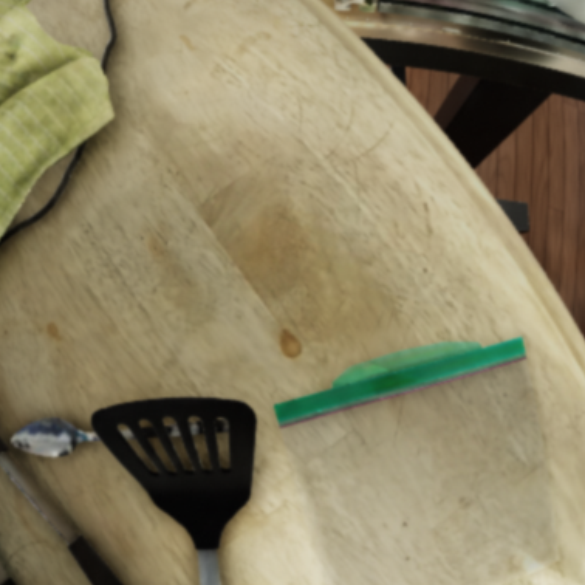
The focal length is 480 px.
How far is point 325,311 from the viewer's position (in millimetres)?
291

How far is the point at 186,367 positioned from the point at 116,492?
96 mm

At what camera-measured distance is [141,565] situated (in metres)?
0.27

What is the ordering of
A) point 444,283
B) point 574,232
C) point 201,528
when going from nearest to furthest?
point 201,528 < point 444,283 < point 574,232

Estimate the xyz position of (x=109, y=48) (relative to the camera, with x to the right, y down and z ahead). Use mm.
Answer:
(-138, -188, 314)

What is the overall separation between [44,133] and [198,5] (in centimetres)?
15.1

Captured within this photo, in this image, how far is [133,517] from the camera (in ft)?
0.90

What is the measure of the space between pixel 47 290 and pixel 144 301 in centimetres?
7.3

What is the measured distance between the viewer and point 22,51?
0.26 meters

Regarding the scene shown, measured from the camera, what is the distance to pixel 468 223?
0.30m

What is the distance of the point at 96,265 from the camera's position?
11.66 inches

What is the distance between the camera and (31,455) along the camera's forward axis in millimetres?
279

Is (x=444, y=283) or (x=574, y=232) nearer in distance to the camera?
(x=444, y=283)

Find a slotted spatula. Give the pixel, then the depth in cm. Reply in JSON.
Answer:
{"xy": [197, 496], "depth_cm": 26.8}

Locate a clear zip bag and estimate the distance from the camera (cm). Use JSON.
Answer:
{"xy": [383, 519], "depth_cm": 27.1}

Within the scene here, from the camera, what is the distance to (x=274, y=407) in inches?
11.06

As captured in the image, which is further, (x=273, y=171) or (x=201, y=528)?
(x=273, y=171)

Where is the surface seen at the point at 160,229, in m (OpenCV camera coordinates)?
(-0.085, -0.042, 0.299)

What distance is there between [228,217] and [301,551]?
0.22 metres

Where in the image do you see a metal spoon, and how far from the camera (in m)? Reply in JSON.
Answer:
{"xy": [37, 435], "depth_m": 0.277}
